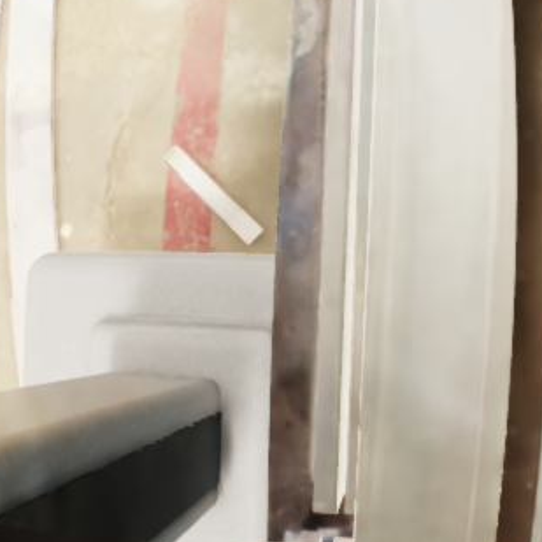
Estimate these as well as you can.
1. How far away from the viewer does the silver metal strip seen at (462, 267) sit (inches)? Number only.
7.2
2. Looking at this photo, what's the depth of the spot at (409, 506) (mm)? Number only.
177
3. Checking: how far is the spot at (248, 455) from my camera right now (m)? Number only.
0.724
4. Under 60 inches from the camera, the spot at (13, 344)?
Yes.
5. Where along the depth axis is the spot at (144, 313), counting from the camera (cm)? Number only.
81.1
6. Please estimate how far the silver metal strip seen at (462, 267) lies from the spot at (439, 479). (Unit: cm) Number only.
6.8
